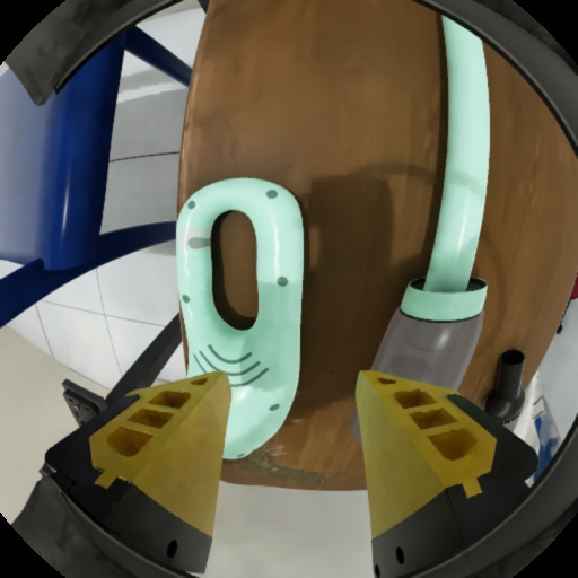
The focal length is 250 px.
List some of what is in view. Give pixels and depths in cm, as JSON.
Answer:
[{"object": "black brush nozzle", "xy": [507, 402], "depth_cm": 20.2}, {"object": "mint green vacuum tube", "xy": [463, 201], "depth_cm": 12.5}]

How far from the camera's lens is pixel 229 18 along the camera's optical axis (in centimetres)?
11.5

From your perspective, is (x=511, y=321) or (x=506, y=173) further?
(x=511, y=321)

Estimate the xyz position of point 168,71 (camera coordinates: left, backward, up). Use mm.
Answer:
(224, -306, 404)

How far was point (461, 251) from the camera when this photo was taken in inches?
5.23

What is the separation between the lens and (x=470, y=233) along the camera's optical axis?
12.8cm

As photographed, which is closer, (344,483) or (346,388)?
(346,388)

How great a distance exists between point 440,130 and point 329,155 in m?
0.097

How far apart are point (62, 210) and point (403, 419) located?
31.8 cm

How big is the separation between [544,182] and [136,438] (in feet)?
1.153

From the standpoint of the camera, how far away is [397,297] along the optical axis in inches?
7.76

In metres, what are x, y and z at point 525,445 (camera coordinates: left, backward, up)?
(-0.051, -0.029, -0.034)

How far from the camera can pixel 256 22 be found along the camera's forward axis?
0.117m

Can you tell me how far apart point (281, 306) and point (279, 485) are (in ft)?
1.155

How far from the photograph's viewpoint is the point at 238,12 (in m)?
0.113

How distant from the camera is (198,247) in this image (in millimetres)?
158

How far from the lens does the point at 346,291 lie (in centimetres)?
19.7

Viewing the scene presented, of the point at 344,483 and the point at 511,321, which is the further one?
the point at 344,483
